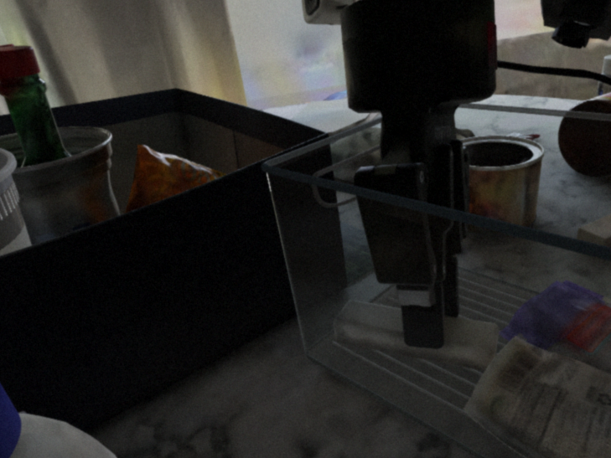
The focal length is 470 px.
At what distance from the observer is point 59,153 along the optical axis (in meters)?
0.315

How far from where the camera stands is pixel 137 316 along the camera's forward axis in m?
0.252

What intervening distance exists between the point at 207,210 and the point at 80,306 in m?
0.074

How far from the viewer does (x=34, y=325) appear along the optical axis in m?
0.222

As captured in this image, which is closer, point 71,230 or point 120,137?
point 71,230

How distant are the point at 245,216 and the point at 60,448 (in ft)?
0.549

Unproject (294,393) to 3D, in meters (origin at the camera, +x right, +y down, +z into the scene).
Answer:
(-0.006, 0.095, 0.269)

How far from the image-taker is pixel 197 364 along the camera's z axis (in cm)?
29.3

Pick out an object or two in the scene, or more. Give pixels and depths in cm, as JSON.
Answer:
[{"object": "green bottle", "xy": [28, 106], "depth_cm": 29.6}]

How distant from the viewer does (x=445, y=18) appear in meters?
0.199

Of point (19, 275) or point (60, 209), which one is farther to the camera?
point (60, 209)

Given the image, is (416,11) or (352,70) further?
(352,70)

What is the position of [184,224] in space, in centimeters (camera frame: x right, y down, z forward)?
(-6.1, -0.2, 24.7)

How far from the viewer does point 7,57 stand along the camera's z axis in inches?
11.12

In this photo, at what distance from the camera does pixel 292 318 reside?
333 mm

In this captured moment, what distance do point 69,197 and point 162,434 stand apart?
153mm

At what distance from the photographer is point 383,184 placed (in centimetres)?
19.0

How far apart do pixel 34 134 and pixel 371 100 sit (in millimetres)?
210
